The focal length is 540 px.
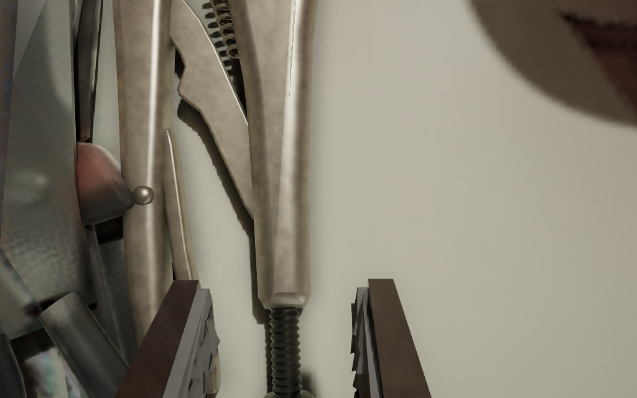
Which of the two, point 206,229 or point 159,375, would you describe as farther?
point 206,229

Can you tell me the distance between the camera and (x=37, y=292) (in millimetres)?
132

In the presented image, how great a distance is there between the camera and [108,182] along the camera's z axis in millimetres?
137

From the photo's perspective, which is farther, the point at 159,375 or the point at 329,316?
the point at 329,316

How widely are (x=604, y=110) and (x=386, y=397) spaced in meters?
0.123

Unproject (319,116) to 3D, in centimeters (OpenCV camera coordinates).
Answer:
(0.0, -2.4, 15.5)

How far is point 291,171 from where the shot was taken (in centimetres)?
13.9

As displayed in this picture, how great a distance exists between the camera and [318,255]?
152 millimetres

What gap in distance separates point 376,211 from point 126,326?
7.7 centimetres

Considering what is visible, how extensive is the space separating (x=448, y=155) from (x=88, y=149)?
0.322 ft

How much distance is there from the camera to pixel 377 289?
0.091 meters

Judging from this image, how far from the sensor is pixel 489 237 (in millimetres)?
153

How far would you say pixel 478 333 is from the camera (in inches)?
5.95

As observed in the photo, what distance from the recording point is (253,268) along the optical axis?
0.152 meters

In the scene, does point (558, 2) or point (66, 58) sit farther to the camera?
point (558, 2)

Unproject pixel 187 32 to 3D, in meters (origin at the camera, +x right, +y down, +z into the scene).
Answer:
(-0.036, -0.045, 0.146)
